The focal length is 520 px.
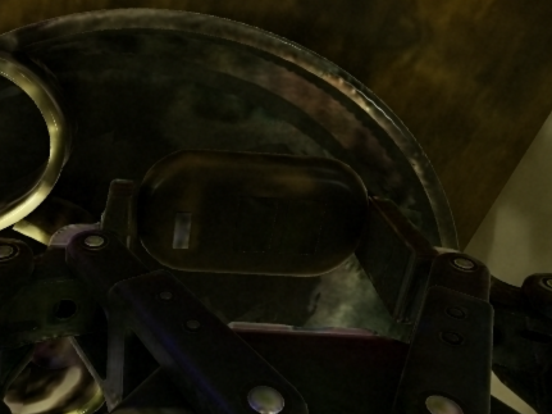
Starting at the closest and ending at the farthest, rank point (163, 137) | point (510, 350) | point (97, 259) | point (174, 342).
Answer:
point (174, 342)
point (97, 259)
point (510, 350)
point (163, 137)

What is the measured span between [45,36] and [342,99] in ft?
0.37

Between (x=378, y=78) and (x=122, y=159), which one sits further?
(x=378, y=78)

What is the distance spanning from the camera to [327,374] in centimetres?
9.0

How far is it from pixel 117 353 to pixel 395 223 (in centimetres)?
8.6

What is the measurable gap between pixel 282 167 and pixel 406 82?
12.9cm

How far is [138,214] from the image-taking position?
152 mm

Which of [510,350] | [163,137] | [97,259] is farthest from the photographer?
[163,137]

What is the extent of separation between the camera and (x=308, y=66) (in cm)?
19.3

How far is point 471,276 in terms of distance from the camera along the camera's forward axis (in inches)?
4.91

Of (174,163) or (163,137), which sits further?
(163,137)

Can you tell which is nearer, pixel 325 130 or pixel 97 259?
pixel 97 259

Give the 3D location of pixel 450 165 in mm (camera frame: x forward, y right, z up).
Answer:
(282, 87, 21)

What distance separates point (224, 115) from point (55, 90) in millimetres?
72

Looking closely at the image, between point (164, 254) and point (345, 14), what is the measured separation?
0.14 meters

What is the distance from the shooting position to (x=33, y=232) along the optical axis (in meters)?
0.20

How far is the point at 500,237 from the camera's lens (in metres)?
0.29

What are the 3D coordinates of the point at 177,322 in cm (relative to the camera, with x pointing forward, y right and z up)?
(8.3, -1.6, -1.9)

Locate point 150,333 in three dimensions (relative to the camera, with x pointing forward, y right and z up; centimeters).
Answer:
(8.2, -2.0, -2.1)

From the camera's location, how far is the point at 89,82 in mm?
204

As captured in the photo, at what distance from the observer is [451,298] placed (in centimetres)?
10.6

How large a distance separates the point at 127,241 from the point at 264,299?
16.4cm

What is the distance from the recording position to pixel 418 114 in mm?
266
